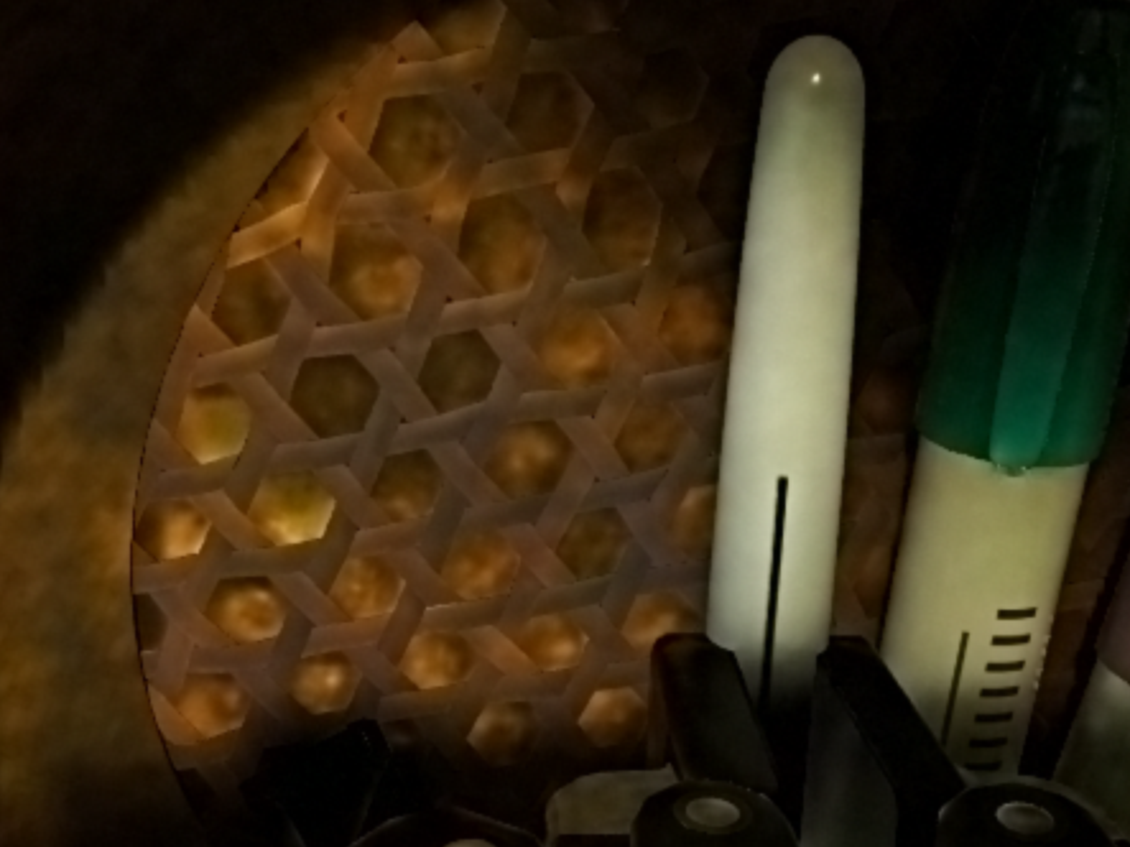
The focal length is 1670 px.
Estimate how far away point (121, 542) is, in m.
0.21
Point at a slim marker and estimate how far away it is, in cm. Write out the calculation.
Pixel: (814, 169)
Edge pixels: (722, 430), (846, 441)
Size in pixels = √((846 − 722)² + (441 − 430)²) = 124 px
Physical size ≈ 1.1 cm
Distance = focal length × physical size / size in pixels = 1670 × 1.1 / 124 = 14.8 cm
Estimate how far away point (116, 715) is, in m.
0.21
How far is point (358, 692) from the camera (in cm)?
21.8
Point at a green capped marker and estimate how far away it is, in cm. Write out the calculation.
Pixel: (968, 544)
Edge pixels: (925, 354), (1114, 395)
Size in pixels = √((1114 − 925)² + (395 − 354)²) = 193 px
Physical size ≈ 2.1 cm
Distance = focal length × physical size / size in pixels = 1670 × 2.1 / 193 = 18.2 cm
